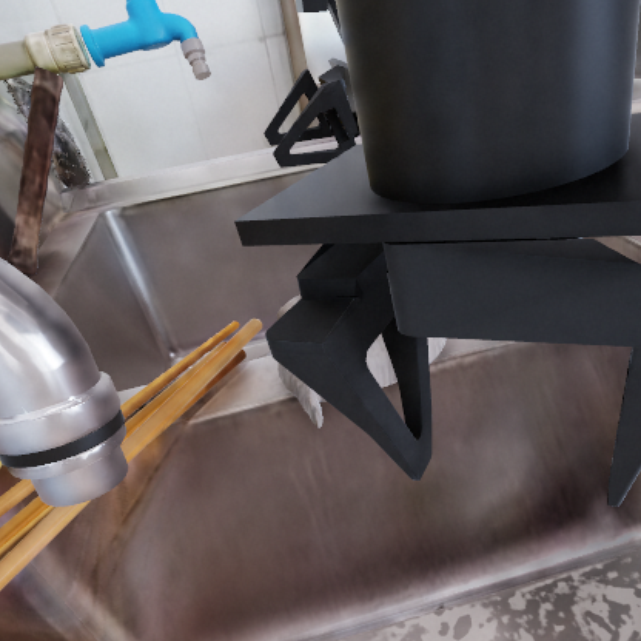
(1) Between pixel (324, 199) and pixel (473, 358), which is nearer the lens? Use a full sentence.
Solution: Of pixel (473, 358) and pixel (324, 199), the camera is closer to pixel (324, 199).
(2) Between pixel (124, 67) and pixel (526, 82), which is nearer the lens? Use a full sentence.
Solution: Of pixel (526, 82) and pixel (124, 67), the camera is closer to pixel (526, 82).
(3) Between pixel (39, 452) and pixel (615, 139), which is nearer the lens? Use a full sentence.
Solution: Of pixel (615, 139) and pixel (39, 452), the camera is closer to pixel (39, 452).
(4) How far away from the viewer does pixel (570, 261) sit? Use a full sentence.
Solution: From the lens, pixel (570, 261) is about 103mm away.
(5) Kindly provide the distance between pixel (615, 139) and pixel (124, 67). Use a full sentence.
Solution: The Euclidean distance from pixel (615, 139) to pixel (124, 67) measures 1361mm.
